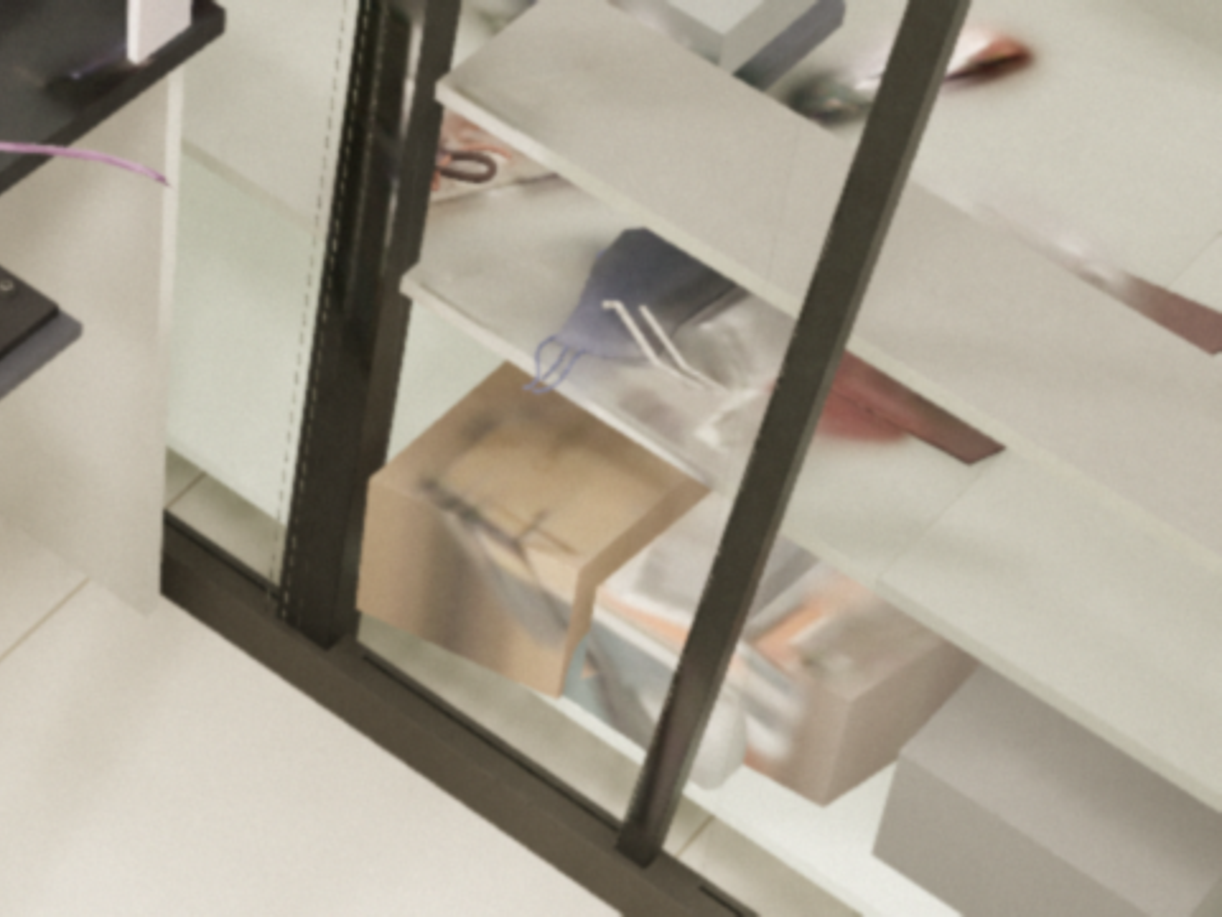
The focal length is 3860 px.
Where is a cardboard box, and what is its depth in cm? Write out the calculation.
Position in the image: (446, 548)
Opposite edges: (364, 530), (513, 598)
Span in pixels = √((513 - 364)² + (598 - 530)²) = 164 px
Real span ≈ 14.3 cm
Depth = focal length × real span / span in pixels = 3860 × 14.3 / 164 = 336.6 cm
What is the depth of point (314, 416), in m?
3.263
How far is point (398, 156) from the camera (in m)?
2.988
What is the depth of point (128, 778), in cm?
342.8
